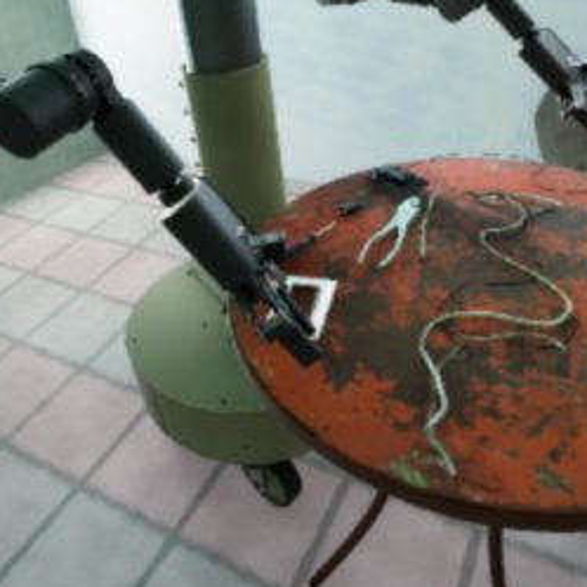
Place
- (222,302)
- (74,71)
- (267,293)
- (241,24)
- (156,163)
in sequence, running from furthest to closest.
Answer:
(222,302) > (241,24) > (267,293) > (156,163) > (74,71)

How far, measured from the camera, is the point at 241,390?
3.928 feet

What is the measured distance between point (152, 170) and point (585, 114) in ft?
2.607

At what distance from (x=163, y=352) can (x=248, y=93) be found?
0.623 m

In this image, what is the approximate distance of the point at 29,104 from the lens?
0.428 metres

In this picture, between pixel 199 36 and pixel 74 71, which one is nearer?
pixel 74 71

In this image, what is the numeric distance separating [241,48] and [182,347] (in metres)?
0.675

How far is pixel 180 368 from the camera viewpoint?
125.9cm

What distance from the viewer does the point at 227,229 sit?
1.771ft

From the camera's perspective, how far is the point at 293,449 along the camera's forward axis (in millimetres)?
1243

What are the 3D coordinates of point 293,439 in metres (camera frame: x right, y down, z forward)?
(-0.001, 0.288, 1.226)

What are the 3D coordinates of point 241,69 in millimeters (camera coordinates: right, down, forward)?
(-86, -372, 924)

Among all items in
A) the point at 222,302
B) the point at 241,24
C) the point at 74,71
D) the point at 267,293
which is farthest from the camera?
the point at 222,302

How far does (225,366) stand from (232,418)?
121mm

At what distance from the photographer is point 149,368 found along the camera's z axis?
4.161ft

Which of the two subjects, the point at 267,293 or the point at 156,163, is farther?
the point at 267,293

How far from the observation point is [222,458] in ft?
4.126

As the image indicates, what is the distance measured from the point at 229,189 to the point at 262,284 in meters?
0.535

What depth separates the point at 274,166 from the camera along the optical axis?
1.061 m

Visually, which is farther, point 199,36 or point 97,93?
point 199,36

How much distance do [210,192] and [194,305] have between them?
0.876 metres

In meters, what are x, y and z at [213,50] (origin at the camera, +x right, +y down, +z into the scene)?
(-0.131, -0.395, 0.899)

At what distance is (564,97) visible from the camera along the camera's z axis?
0.984 metres
